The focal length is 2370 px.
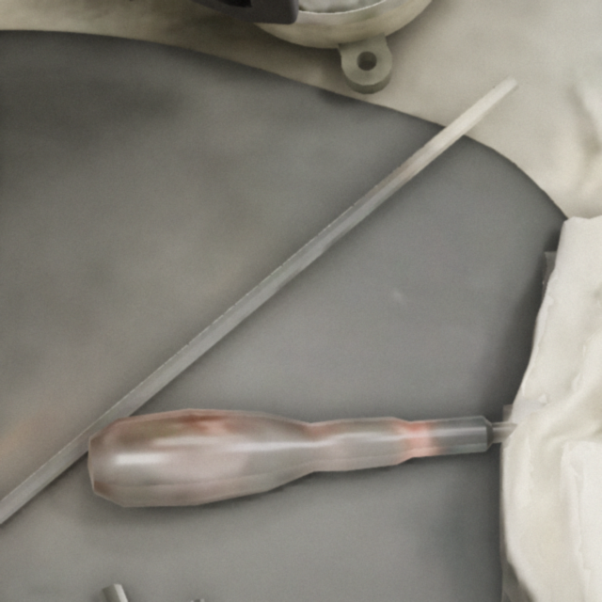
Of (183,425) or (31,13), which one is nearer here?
(183,425)

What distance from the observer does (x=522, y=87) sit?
603 mm

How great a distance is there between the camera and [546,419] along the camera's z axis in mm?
556

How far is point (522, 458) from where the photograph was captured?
1.822ft

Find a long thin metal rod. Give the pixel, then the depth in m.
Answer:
(69, 456), 0.575 m

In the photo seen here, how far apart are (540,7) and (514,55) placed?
1.5cm

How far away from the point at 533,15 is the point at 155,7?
0.097 meters

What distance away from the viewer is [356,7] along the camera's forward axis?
60.6cm

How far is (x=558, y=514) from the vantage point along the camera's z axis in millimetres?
543

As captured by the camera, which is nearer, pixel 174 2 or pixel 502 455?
pixel 502 455

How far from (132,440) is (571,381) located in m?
0.105

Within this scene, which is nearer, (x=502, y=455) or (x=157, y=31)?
(x=502, y=455)

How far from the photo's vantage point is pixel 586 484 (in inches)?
20.93

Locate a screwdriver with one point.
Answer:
(176, 443)

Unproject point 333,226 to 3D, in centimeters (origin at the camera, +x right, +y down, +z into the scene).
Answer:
(0.8, -1.9, 59.1)

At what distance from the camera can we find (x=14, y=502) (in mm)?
572

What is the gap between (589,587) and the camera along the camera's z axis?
1.749 feet

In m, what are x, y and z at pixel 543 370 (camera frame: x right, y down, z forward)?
(0.058, 0.016, 0.565)
